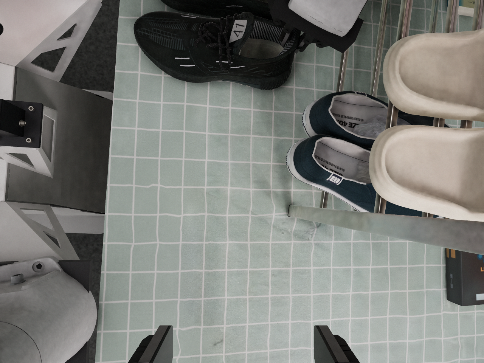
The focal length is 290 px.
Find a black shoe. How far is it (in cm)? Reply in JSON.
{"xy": [211, 56], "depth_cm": 45.2}
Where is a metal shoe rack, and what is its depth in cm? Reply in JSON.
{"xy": [471, 233], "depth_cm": 18.8}
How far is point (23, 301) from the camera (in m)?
0.359
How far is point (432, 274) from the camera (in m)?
0.577
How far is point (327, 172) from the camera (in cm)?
39.9
